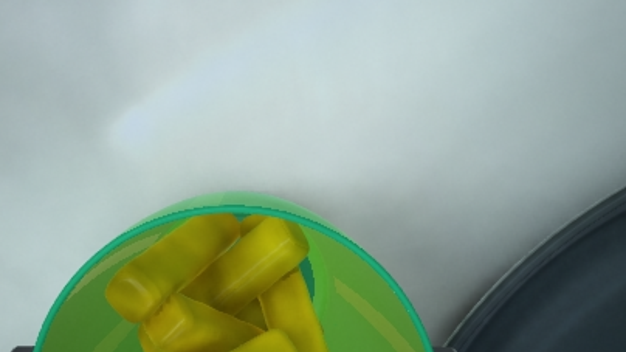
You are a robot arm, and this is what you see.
So how far away from us is the spot at (62, 155) in this picture?
226 millimeters from the camera.
What's the spatial distance between the toy chip at (202, 234) and the spot at (211, 250)?
Estimated: 5 millimeters.
What's the 3D distance the spot at (623, 42) to the spot at (62, 155)?
Roughly 151 millimeters in a straight line.
What's the distance from my viewpoint to the toy chip at (202, 234)?
Close to 208 millimeters.
What is the depth value of the spot at (211, 250)?
207 millimeters or so.
Range to the spot at (205, 245)?
Around 205 millimeters.
The spot at (518, 65) to the spot at (205, 245), how far?
Close to 95 millimeters.
Could you check if the spot at (516, 28) is closer to the camera than 100 millimeters? (Y/N)
N.
